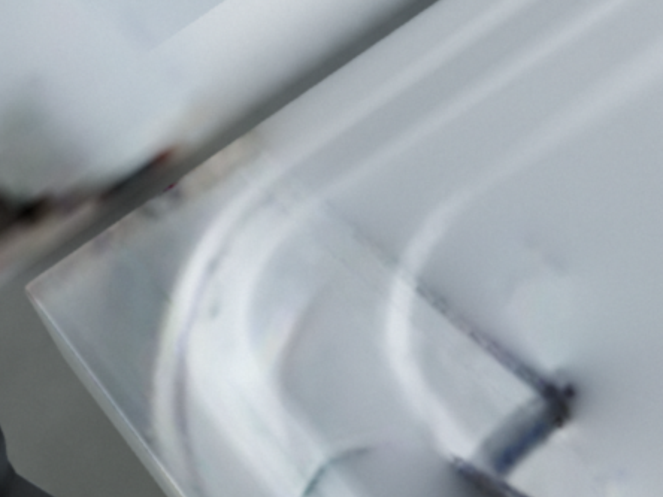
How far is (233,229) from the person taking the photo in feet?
2.64

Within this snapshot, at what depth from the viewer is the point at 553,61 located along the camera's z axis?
32.08 inches

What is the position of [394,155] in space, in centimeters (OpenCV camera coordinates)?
(1.6, -2.3, 81.0)

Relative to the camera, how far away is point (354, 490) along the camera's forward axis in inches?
30.07

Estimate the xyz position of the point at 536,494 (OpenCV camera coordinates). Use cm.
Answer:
(4.7, 5.7, 75.4)

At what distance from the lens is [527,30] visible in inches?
32.22

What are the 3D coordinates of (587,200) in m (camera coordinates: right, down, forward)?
(0.062, -0.011, 0.793)

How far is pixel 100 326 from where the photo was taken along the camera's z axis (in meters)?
0.80

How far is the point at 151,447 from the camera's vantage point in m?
0.78

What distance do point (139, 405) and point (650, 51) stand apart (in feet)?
0.50

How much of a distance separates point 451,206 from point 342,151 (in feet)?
0.10

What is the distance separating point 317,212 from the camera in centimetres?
80.7

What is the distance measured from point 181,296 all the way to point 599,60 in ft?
0.39

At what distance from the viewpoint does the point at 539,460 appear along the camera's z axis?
2.489ft

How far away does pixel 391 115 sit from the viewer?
2.668 ft
